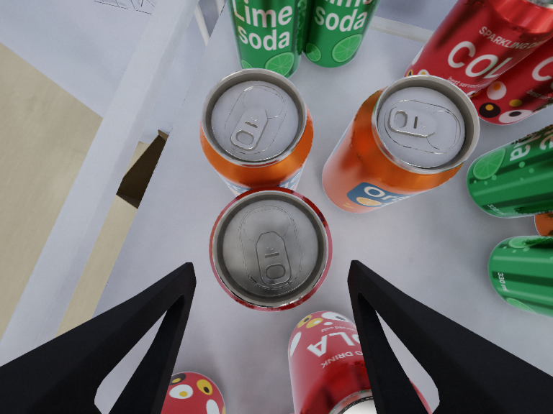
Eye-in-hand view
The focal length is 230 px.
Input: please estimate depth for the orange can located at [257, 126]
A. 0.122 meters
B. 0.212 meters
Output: A.
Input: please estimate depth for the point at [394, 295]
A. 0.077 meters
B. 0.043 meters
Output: A.
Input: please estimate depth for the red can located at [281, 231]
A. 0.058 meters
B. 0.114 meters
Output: B.
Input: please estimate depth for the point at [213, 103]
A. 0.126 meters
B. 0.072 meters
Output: A.
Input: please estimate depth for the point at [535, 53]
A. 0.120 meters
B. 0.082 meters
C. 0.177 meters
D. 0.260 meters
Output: C.
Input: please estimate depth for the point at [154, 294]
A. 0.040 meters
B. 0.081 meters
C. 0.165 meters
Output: B.
